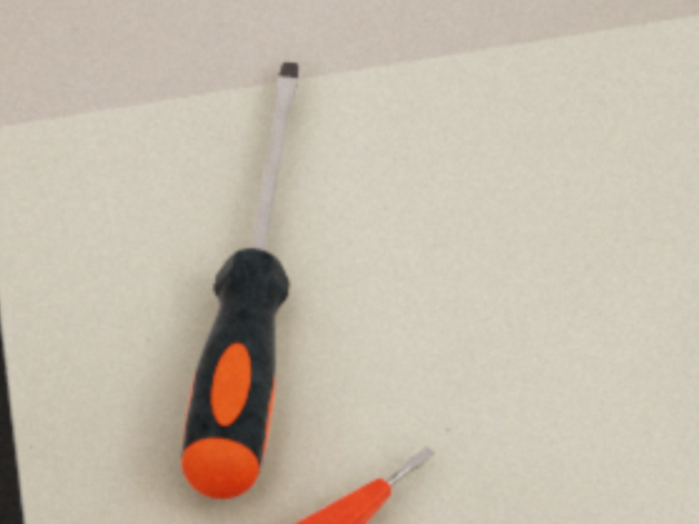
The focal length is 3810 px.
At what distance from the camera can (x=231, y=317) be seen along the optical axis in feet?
3.65

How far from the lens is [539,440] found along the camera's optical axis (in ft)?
3.64

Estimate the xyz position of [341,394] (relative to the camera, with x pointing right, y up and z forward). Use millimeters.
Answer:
(-2, -39, 1119)

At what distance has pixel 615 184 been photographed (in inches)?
46.58

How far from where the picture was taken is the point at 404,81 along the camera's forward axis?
1212 mm

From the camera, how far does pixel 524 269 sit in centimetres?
115.7

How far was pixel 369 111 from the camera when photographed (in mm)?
1202

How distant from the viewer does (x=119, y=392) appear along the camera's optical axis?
3.666ft

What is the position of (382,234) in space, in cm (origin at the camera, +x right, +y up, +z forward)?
(1.0, 0.8, 116.5)

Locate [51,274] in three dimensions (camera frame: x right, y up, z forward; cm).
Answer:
(-9.0, -0.4, 114.9)

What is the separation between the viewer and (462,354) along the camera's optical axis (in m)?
1.13

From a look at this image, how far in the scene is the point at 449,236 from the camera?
3.823 ft
